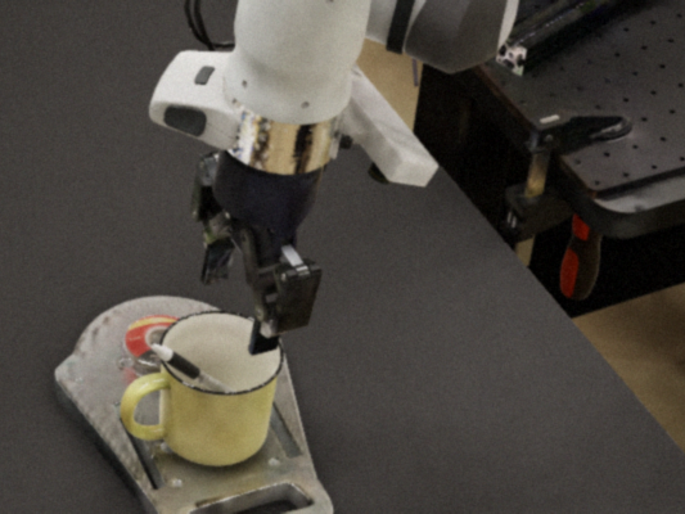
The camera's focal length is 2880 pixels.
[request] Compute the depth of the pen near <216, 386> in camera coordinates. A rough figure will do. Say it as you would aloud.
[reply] two hundred twenty-three centimetres
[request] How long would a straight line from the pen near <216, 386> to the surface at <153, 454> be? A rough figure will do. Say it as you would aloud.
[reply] seven centimetres
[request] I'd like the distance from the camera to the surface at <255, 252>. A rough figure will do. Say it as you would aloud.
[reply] two hundred five centimetres
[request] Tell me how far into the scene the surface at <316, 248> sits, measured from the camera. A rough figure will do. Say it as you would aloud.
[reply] two hundred forty-eight centimetres
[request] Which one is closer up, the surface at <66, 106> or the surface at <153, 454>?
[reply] the surface at <153, 454>
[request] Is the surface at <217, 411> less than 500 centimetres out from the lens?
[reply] yes
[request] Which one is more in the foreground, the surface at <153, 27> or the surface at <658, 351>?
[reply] the surface at <153, 27>
